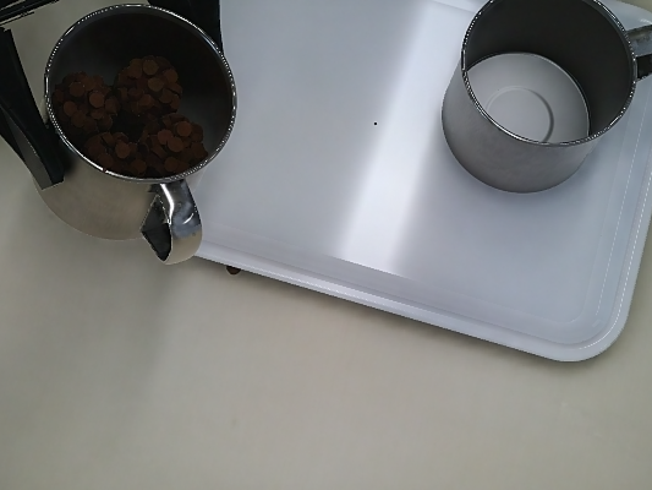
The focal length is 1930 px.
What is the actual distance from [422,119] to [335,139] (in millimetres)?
46

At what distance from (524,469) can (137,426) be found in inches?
7.35

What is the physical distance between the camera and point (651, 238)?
974 millimetres

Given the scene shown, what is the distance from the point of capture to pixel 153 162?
84.9 cm

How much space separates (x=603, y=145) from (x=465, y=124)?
3.58 inches

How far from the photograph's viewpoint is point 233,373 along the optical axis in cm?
93.2

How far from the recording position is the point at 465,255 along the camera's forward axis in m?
0.958

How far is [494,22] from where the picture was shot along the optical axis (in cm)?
94.4

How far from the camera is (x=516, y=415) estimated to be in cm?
93.9

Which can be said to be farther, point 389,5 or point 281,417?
point 389,5

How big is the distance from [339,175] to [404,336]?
3.43 inches

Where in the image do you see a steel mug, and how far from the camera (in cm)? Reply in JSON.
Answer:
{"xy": [511, 112], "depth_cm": 98.1}

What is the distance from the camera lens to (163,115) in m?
0.859

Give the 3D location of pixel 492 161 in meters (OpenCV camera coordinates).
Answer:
(0.081, -0.041, 0.937)

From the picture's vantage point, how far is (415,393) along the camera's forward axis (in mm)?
938

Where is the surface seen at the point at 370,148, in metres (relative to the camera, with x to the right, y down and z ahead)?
(0.022, -0.048, 0.971)

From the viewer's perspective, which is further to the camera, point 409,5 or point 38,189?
point 409,5

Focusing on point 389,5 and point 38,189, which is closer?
point 38,189
